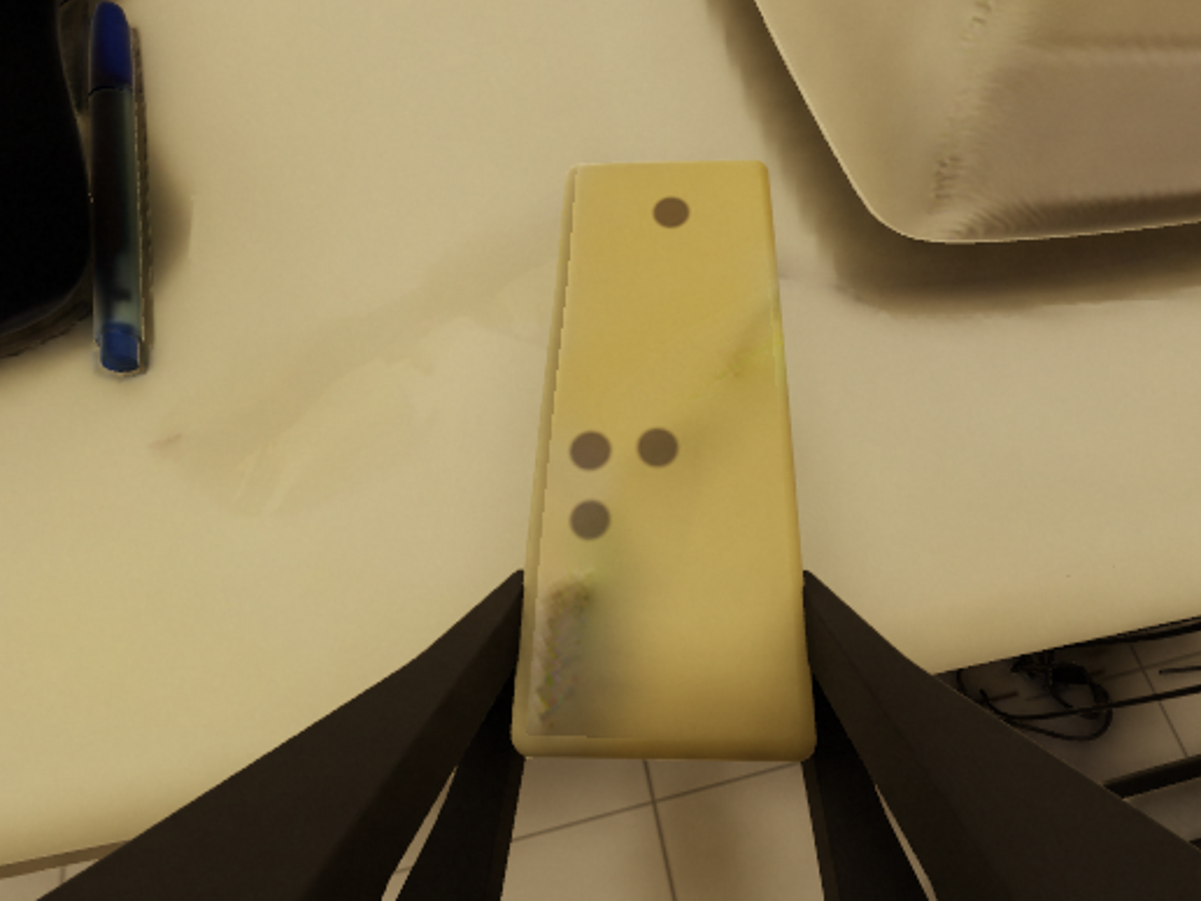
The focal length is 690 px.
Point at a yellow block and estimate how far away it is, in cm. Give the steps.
Position in the image: (645, 550)
Edge pixels: (535, 462), (793, 462)
Apparent size = 793 - 535 = 258 px
Actual size ≈ 4.2 cm
Depth = focal length × actual size / apparent size = 690 × 4.2 / 258 = 11.2 cm
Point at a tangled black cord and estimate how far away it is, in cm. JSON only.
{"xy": [1057, 674], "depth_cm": 90.4}
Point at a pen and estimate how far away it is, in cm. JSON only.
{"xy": [115, 336], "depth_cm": 18.1}
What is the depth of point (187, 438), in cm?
17.9
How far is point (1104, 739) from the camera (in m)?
0.89
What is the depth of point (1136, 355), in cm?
18.4
